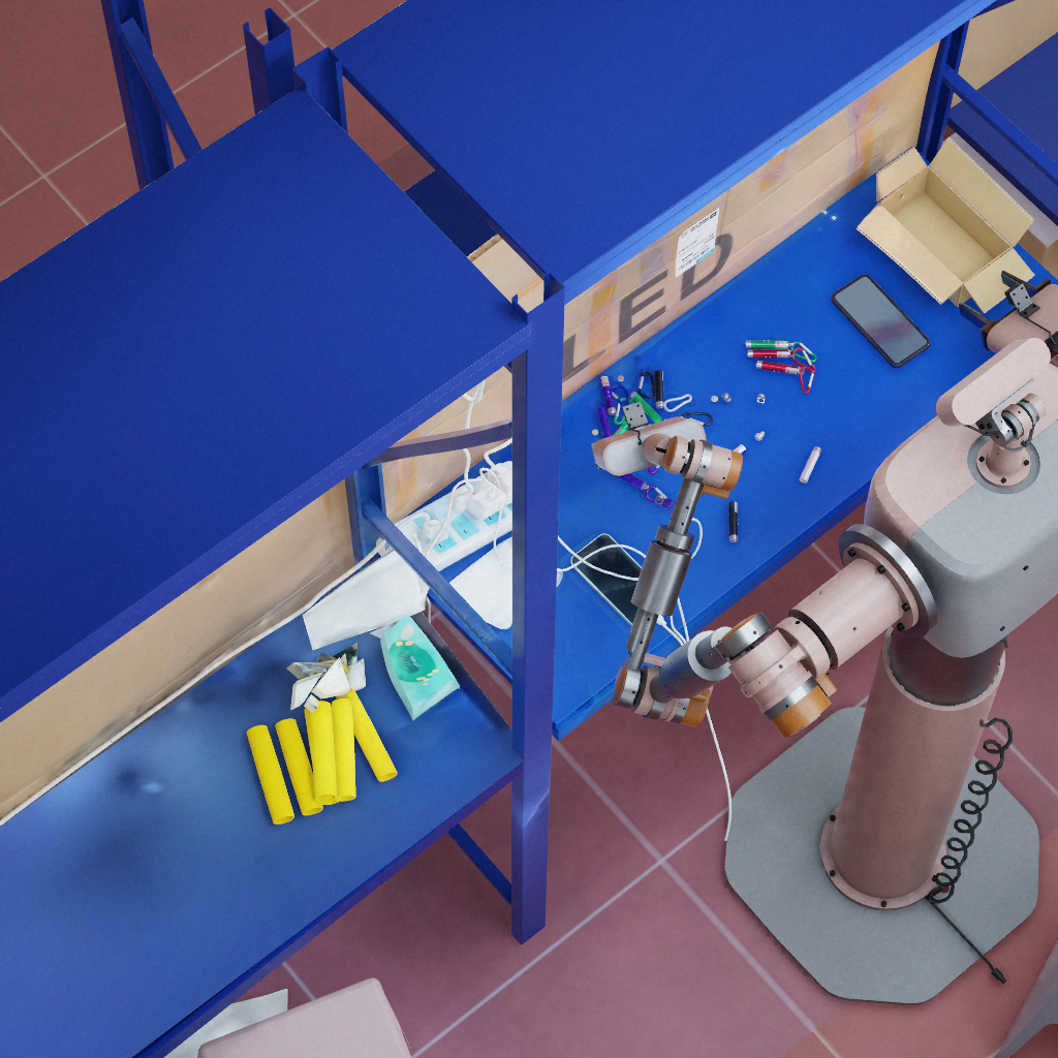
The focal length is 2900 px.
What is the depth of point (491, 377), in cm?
412.4
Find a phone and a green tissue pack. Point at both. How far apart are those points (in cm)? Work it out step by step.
Phone: at (867, 294), depth ≈ 445.0 cm
Green tissue pack: at (403, 652), depth ≈ 413.6 cm
Difference in the image plane ≈ 88.1 cm
Depth difference = 445.0 − 413.6 = 31.4 cm
Distance = √(difference in the image plane² + depth difference²) = √(88.1² + 31.4²) = 93.5 cm
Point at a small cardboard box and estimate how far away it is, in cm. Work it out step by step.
Position in the image: (968, 261)
Opposite edges: (908, 273), (995, 182)
Span in pixels = √((995 − 908)² + (273 − 182)²) = 126 px
Physical span ≈ 19.9 cm
Distance from the camera = focal length × physical span / span in pixels = 2900 × 19.9 / 126 = 458.0 cm
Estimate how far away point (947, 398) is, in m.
3.518
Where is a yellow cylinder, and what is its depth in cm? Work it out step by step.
Position in the image: (304, 795)
Opposite edges: (284, 719), (313, 813)
Span in pixels = √((313 − 284)² + (813 − 719)²) = 98 px
Physical span ≈ 14.4 cm
Distance from the camera = focal length × physical span / span in pixels = 2900 × 14.4 / 98 = 426.1 cm
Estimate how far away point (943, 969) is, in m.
4.775
